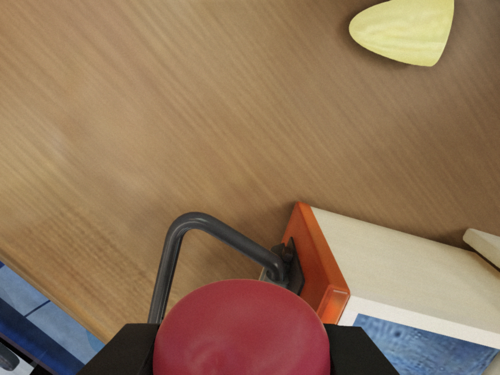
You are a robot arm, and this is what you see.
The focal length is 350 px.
[request] What's the along-axis gap between the gripper tips and the drawer cabinet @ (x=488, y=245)? Measure in m. Digits only.
[reply] 0.09
[request] Can you tell how far the drawer @ (x=366, y=262) is from the camera? Measure in m. Digits only.
[reply] 0.15
[request] Compute the lateral displacement of the drawer cabinet from the center of the fingertips. Measure in m. Digits only. Use signs: + is left.
[reply] -0.13
[request] Is it a move to the right to line the TCP up with the drawer @ (x=366, y=262)? (Y/N)
[reply] Y
